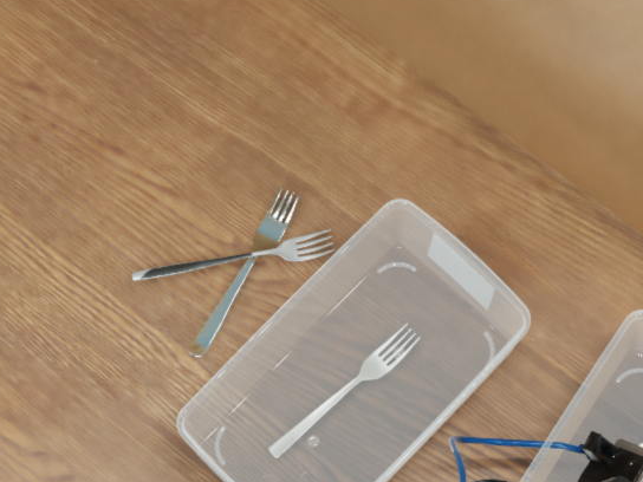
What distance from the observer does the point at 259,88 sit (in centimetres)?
250.3

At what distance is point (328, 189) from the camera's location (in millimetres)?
2467

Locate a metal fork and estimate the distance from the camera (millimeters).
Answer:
[283, 251], 2443 millimeters

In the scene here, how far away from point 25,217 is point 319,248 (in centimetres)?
29.4

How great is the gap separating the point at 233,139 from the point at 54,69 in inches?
7.78

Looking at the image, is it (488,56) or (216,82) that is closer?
(488,56)

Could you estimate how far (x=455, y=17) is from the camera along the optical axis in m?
2.318

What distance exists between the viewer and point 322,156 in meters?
2.479

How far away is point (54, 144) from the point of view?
248.8cm

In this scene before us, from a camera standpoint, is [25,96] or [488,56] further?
[25,96]

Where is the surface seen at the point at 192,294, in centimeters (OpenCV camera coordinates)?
(-12.7, 5.3, 243.5)

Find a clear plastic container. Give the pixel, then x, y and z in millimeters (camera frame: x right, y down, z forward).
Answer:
(273, 371), at (-46, 126, 2406)

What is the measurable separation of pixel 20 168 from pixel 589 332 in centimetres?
58.7

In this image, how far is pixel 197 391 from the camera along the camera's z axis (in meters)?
2.404

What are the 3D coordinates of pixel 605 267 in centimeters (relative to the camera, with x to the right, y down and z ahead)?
(27.9, 2.6, 243.5)

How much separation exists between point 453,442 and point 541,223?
0.337m

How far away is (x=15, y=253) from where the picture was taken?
2.453 metres

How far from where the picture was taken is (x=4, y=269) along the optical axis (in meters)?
2.447
